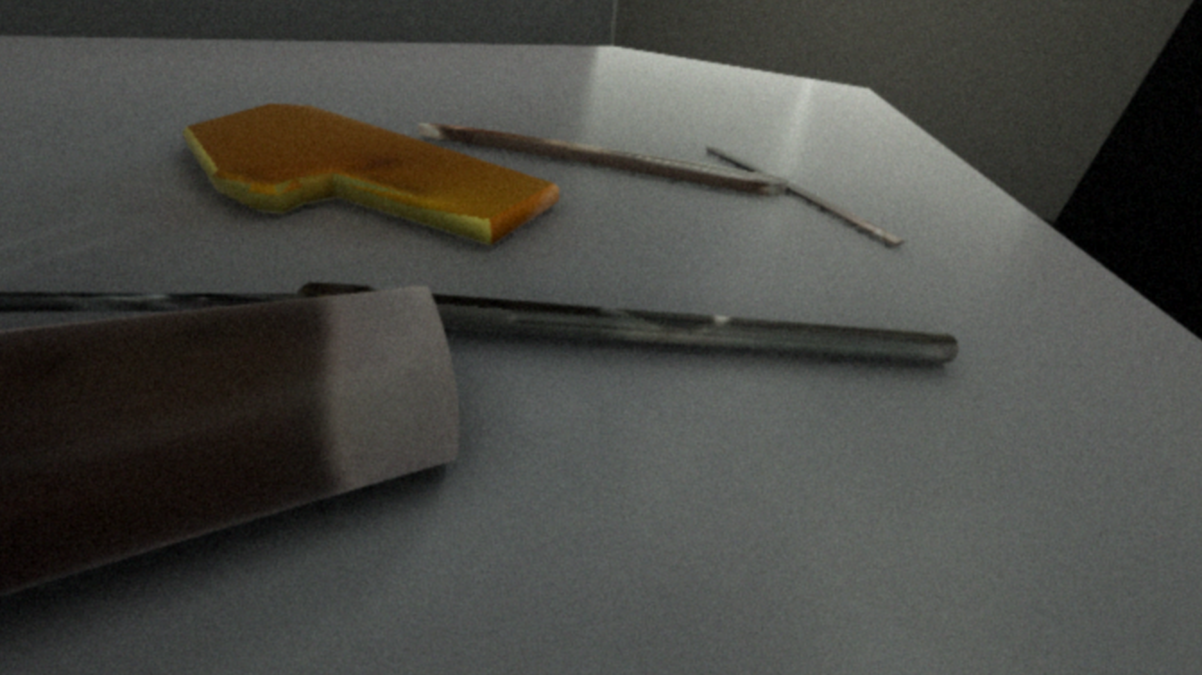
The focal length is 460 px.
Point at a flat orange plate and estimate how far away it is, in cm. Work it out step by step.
Position in the image: (488, 203)
Edges: (186, 144), (558, 198)
Size in pixels = sqrt((558 - 186)**2 + (198 - 144)**2) = 376 px
True size ~ 11.2 cm
Depth = focal length * true size / size in pixels = 460 * 11.2 / 376 = 13.7 cm
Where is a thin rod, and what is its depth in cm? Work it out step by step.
Position in the image: (735, 179)
Edges: (419, 124), (786, 188)
Size in pixels = sqrt((786 - 419)**2 + (188 - 124)**2) = 373 px
True size ~ 16.3 cm
Depth = focal length * true size / size in pixels = 460 * 16.3 / 373 = 20.1 cm
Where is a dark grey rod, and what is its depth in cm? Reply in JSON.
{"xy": [706, 333], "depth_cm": 9.2}
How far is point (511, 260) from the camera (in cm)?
11.9
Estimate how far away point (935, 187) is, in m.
0.258
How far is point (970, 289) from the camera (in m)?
0.142
